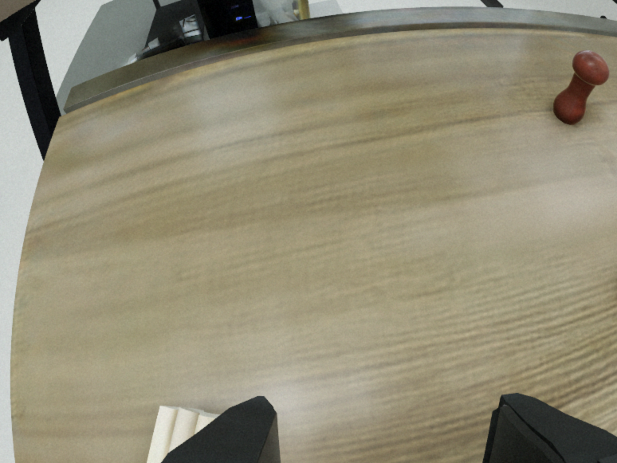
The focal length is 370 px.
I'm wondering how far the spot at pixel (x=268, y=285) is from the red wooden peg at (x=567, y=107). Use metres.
roughly 0.231 metres
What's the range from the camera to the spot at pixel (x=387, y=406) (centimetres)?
The depth is 15.2 centimetres.
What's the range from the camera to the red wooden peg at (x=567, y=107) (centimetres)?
Around 20.4 centimetres.
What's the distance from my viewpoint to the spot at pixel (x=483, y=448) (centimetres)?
Estimated at 13.6 centimetres.
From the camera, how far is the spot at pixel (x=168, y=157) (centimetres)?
Approximately 23.5 centimetres.
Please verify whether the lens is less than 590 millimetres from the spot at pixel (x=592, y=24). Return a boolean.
true
